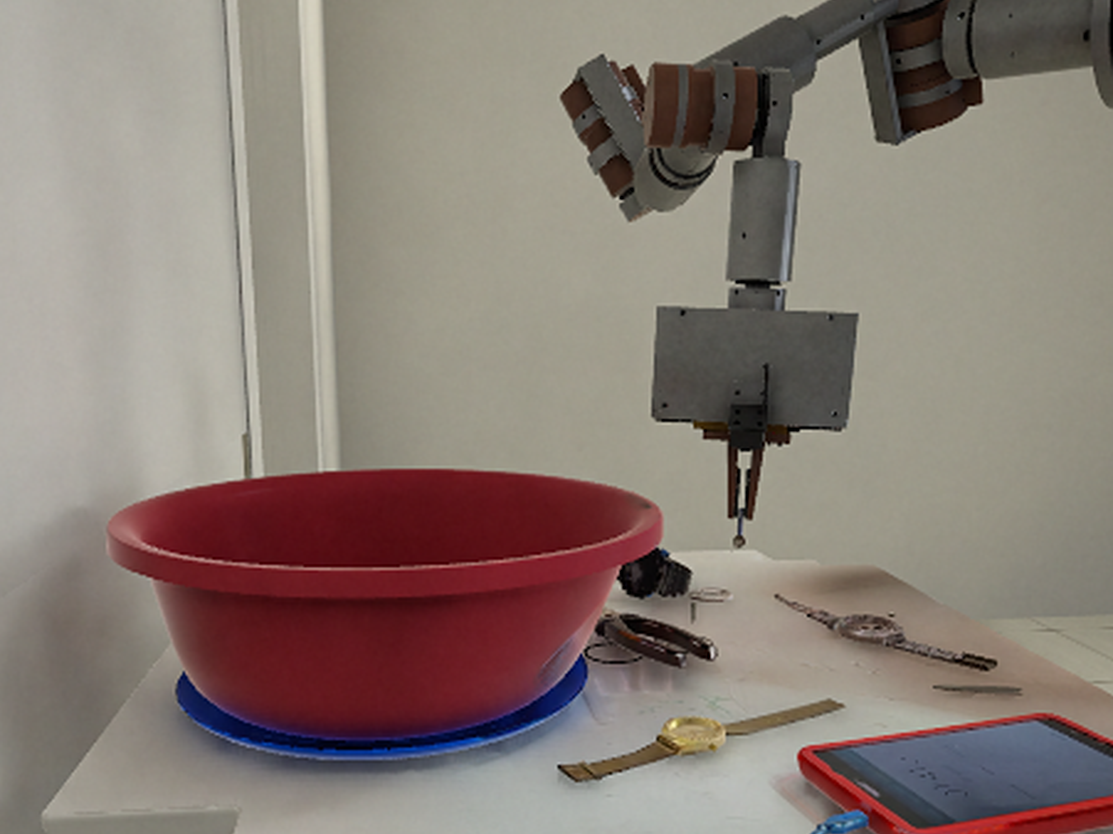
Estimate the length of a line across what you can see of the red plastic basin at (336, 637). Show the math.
True size ~ 26.2 cm
Edges: (157, 604), (604, 604)
Apparent size = 604 - 157 = 447 px
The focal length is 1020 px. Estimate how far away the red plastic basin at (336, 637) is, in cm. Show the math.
Depth = focal length * true size / apparent size = 1020 * 26.2 / 447 = 59.8 cm
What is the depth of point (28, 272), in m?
0.621
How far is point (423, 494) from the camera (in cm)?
83.7
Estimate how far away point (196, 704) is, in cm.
66.7
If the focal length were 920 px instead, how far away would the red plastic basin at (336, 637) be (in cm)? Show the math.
Depth = focal length * true size / apparent size = 920 * 26.2 / 447 = 53.9 cm
